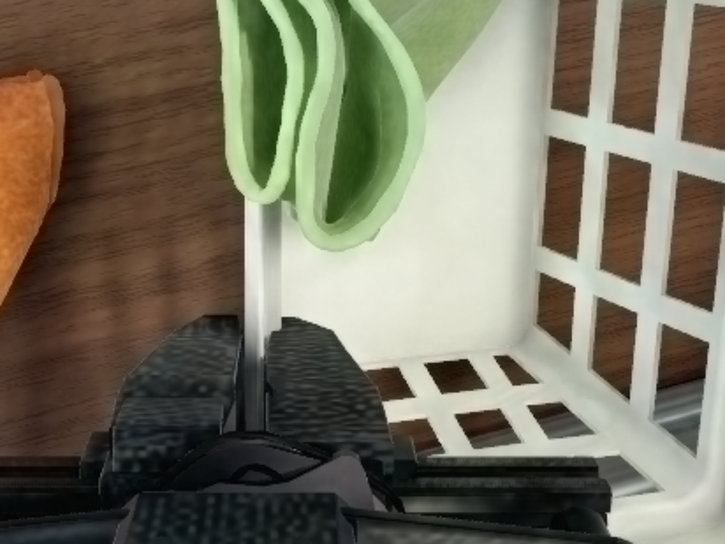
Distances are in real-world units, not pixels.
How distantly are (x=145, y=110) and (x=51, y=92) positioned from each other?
0.082 feet

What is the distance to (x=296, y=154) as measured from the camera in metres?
0.16

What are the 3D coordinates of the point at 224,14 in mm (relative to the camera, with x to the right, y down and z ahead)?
(-19, -35, 164)

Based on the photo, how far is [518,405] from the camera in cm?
25.7

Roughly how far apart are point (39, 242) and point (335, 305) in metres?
0.07

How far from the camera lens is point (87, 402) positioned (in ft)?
0.89

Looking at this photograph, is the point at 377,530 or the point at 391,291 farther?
the point at 391,291

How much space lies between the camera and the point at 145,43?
25.3cm

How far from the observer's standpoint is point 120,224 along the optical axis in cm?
26.2

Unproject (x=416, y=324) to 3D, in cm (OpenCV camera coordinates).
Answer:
(1.2, 1.2, 26.8)

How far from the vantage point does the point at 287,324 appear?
0.658 feet

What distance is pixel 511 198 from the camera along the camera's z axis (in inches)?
10.47

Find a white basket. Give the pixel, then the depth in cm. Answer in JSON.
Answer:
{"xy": [395, 287], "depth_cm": 26.3}

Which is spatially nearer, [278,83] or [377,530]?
[377,530]

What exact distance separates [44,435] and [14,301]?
0.03 m

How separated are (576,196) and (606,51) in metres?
0.06

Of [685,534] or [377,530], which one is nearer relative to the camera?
[377,530]

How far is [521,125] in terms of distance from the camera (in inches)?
10.30
